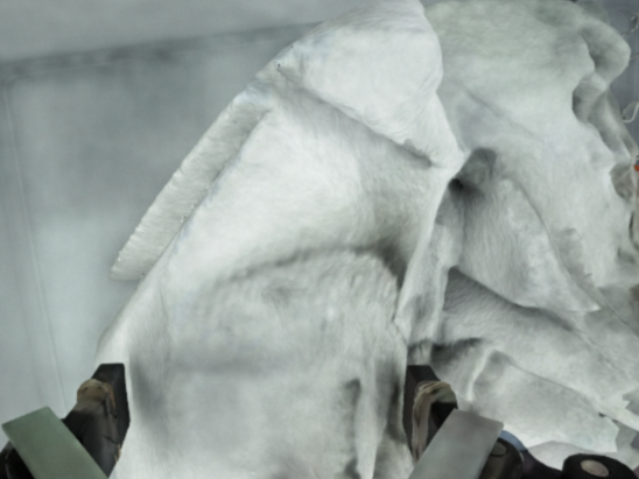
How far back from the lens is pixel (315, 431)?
About 139mm.
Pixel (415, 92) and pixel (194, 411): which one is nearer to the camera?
Pixel (415, 92).
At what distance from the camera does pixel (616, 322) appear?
About 154mm.
